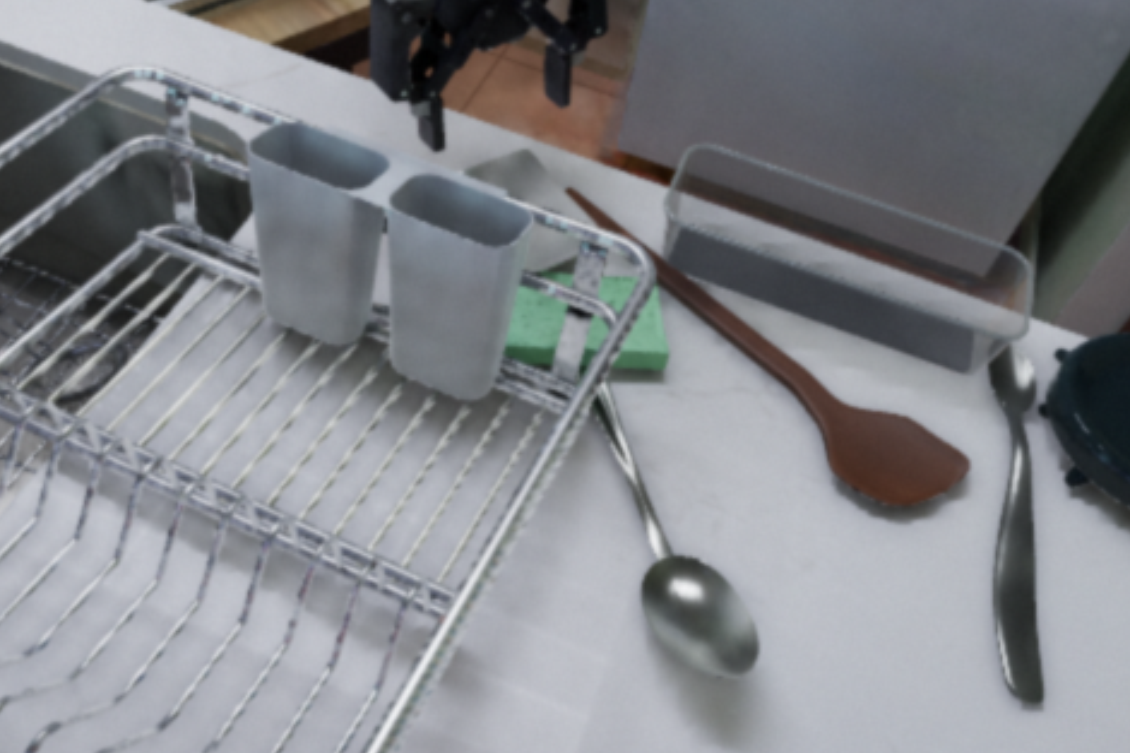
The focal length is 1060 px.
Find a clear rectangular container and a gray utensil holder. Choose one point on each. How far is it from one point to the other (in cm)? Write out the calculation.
Clear rectangular container: at (917, 275), depth ~ 71.2 cm
Gray utensil holder: at (311, 212), depth ~ 55.2 cm
Offset in the image plane ~ 36.4 cm
Depth offset = 71.2 - 55.2 = 16.0 cm
Distance = sqrt(offset in the image plane**2 + depth offset**2) = sqrt(36.4**2 + 16.0**2) = 39.8 cm
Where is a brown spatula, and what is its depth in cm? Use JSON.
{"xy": [905, 463], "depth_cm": 62.4}
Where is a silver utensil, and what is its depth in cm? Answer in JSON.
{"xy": [1018, 378], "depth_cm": 68.4}
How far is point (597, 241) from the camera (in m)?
0.55
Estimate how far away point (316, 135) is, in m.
0.58
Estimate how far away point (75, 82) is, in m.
0.76
